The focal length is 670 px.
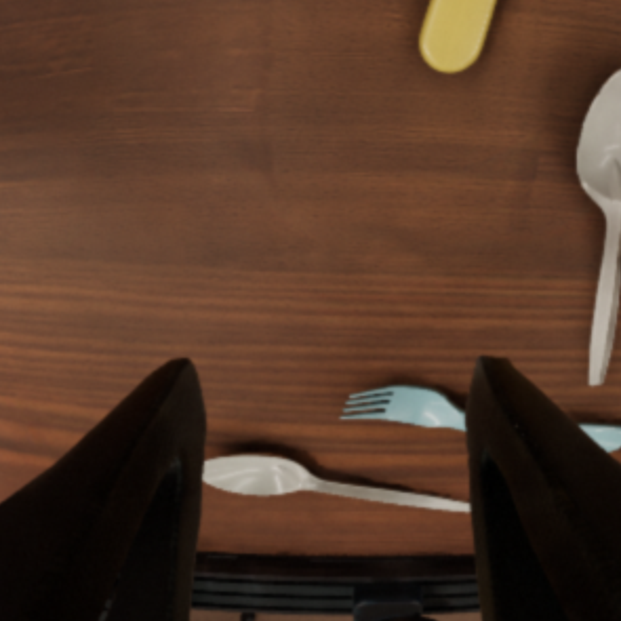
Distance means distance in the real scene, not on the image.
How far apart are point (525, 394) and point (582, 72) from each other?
6.87 inches

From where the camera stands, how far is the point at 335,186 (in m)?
0.25

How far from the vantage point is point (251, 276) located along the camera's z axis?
277mm

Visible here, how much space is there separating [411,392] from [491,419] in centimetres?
22.8

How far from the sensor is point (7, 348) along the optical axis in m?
0.31

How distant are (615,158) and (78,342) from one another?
24.9 centimetres

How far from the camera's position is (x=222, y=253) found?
270mm

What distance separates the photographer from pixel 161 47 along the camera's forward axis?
0.22m

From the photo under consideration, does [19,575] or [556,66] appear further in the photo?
[556,66]

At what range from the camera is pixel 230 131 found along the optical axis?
9.27 inches

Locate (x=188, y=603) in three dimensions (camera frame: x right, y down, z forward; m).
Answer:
(-0.018, 0.042, 0.090)

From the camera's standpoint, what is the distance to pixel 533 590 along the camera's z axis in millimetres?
81

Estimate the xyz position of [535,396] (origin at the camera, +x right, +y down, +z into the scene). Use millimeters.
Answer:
(29, 11, 82)

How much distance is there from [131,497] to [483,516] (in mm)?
48

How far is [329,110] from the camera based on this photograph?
22.9cm

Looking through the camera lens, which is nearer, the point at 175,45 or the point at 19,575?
the point at 19,575

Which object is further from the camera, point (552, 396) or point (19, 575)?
point (552, 396)
